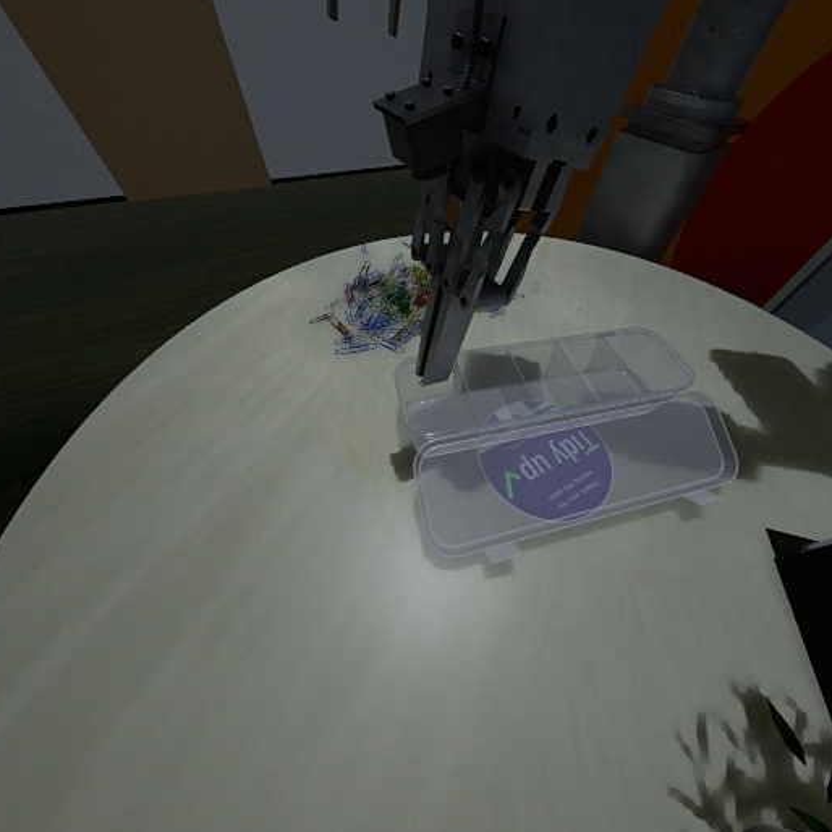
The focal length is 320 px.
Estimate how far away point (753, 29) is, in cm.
40.0
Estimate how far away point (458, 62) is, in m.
0.122
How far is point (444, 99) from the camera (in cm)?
11.3
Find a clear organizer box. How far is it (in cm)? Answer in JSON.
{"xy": [488, 452], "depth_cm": 25.8}
